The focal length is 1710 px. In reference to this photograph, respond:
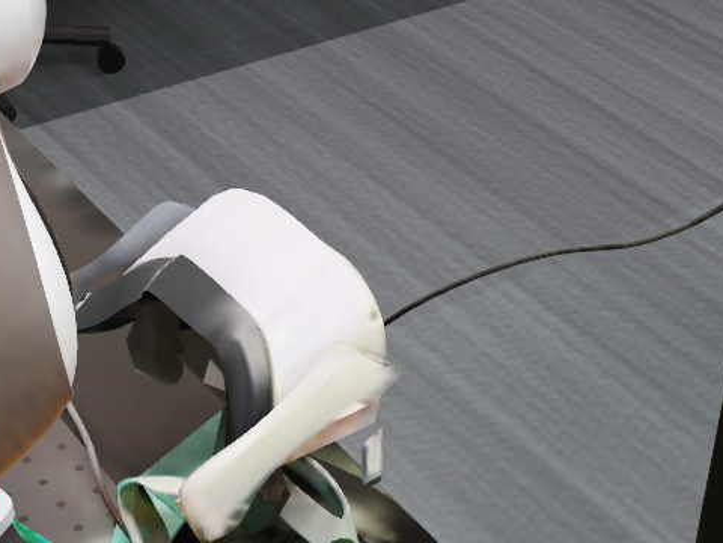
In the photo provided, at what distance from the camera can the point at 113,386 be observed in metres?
1.199

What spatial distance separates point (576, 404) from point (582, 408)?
0.011 meters

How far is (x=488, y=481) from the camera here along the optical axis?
2.417m

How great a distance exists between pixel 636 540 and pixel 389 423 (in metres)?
0.412

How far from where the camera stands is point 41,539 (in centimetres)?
101.1

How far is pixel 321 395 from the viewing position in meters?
0.893

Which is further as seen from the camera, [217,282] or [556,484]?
[556,484]

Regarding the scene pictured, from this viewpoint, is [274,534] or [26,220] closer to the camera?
[26,220]

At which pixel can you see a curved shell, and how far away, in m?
(274, 353), 0.908 m

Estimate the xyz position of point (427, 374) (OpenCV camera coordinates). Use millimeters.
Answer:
(101, 158, 2621)

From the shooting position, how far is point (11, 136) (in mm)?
1489

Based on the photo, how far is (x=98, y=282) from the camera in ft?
4.284

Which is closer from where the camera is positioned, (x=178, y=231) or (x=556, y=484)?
(x=178, y=231)

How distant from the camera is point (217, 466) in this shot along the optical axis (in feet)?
2.849

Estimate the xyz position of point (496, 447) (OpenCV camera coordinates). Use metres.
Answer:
(0.196, 0.255, 2.482)

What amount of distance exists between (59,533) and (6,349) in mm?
570

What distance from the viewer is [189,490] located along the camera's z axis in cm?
86.0

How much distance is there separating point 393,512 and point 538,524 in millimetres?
1289
